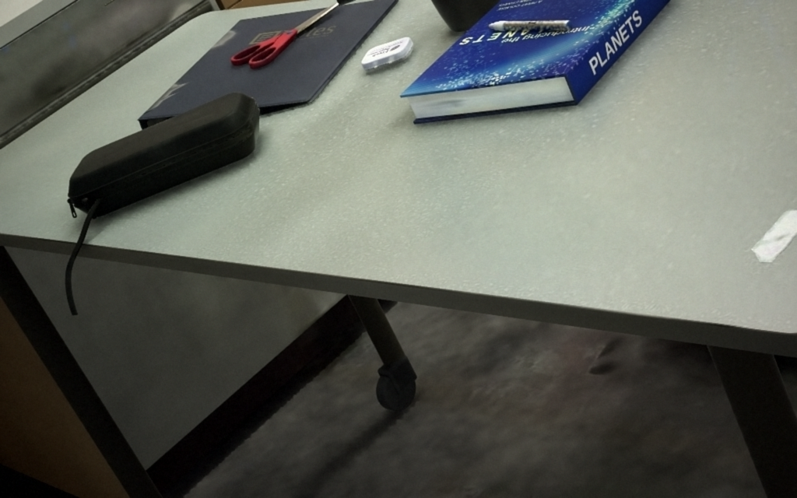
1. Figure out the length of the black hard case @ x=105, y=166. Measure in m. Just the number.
0.24
